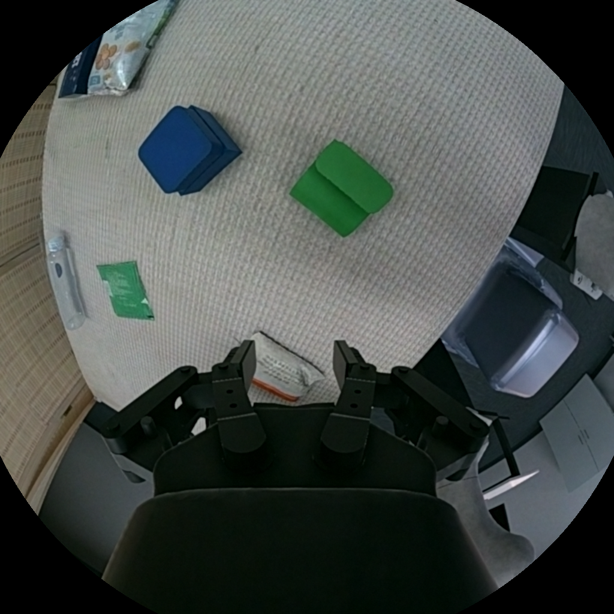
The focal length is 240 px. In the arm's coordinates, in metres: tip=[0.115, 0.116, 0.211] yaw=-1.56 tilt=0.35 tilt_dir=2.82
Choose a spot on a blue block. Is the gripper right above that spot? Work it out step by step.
Blue block: at (179, 141)
Where the gripper would land: (308, 276)
Offset right in the image ≈ -0.101 m
Offset up in the image ≈ 0.144 m
Image right, in the arm's axes = (cos(yaw), sin(yaw)) = (cos(-1.56), sin(-1.56)) = (0.011, -1.000)
Image up, in the arm's axes = (-sin(yaw), cos(yaw)) = (1.000, 0.011)
Move = offset right × image right + offset up × image up = -0.101 × (0.011, -1.000) + 0.144 × (1.000, 0.011) = (0.143, 0.103) m
Goal = tip + move = (0.115, 0.116) + (0.143, 0.103) = (0.258, 0.219) m
Distance to move = √(0.143² + 0.103²) = 0.176 m
Lined up (within 0.02 m)? 0.176 ≥ 0.02, so no
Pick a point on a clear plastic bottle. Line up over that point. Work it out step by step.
Clear plastic bottle: at (62, 262)
Where the gripper would land: (308, 276)
Offset right in the image ≈ -0.400 m
Offset up in the image ≈ 0.036 m
Image right, in the arm's axes = (cos(yaw), sin(yaw)) = (cos(-1.56), sin(-1.56)) = (0.011, -1.000)
Image up, in the arm's axes = (-sin(yaw), cos(yaw)) = (1.000, 0.011)
Move = offset right × image right + offset up × image up = -0.400 × (0.011, -1.000) + 0.036 × (1.000, 0.011) = (0.032, 0.400) m
Goal = tip + move = (0.115, 0.116) + (0.032, 0.400) = (0.147, 0.516) m
Distance to move = √(0.032² + 0.400²) = 0.401 m
Lined up before moving (within 0.02 m)? 0.401 ≥ 0.02, so no
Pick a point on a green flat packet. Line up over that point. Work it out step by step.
Green flat packet: at (112, 277)
Where the gripper would land: (308, 276)
Offset right in the image ≈ -0.298 m
Offset up in the image ≈ -0.006 m
Image right, in the arm's axes = (cos(yaw), sin(yaw)) = (cos(-1.56), sin(-1.56)) = (0.011, -1.000)
Image up, in the arm's axes = (-sin(yaw), cos(yaw)) = (1.000, 0.011)
Move = offset right × image right + offset up × image up = -0.298 × (0.011, -1.000) + (-0.006) × (1.000, 0.011) = (-0.009, 0.298) m
Goal = tip + move = (0.115, 0.116) + (-0.009, 0.298) = (0.106, 0.414) m
Distance to move = √((-0.009)² + 0.298²) = 0.298 m
Lined up before moving (within 0.02 m)? 0.298 ≥ 0.02, so no
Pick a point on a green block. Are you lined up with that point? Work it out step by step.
Green block: at (322, 191)
Where the gripper would land: (308, 276)
Offset right in the image ≈ 0.011 m
Offset up in the image ≈ 0.094 m
Image right, in the arm's axes = (cos(yaw), sin(yaw)) = (cos(-1.56), sin(-1.56)) = (0.011, -1.000)
Image up, in the arm's axes = (-sin(yaw), cos(yaw)) = (1.000, 0.011)
Move = offset right × image right + offset up × image up = 0.011 × (0.011, -1.000) + 0.094 × (1.000, 0.011) = (0.094, -0.010) m
Goal = tip + move = (0.115, 0.116) + (0.094, -0.010) = (0.209, 0.106) m
Distance to move = √(0.094² + (-0.010)²) = 0.095 m
Lined up (within 0.02 m)? 0.095 ≥ 0.02, so no
